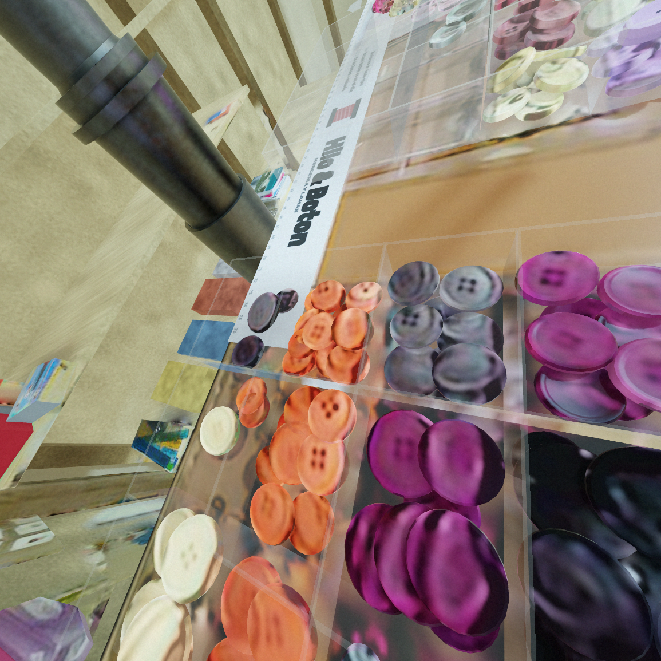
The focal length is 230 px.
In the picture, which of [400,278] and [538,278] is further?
[400,278]

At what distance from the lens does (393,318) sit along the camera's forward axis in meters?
0.099

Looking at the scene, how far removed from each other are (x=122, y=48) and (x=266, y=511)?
0.522 m

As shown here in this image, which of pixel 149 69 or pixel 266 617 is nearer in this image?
pixel 266 617

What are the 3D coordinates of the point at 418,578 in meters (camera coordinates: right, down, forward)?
(0.025, 0.069, 0.058)

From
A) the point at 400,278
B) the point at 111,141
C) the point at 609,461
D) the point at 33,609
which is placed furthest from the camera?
the point at 33,609

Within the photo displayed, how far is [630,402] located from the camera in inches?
2.43

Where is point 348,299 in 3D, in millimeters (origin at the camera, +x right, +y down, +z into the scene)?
(11, -14, 117)

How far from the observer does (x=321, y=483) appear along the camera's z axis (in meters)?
0.081

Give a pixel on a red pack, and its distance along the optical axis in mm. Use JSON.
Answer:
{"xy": [5, 436], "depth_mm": 504}

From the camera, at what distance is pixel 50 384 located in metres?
0.534

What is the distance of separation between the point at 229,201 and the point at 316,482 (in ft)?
1.670

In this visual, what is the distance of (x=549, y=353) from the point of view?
69 millimetres

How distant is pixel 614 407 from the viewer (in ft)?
0.197

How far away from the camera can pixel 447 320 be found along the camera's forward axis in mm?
92

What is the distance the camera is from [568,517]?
5.5 centimetres

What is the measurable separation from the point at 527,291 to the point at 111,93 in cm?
50.1

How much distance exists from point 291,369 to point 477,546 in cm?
8.8
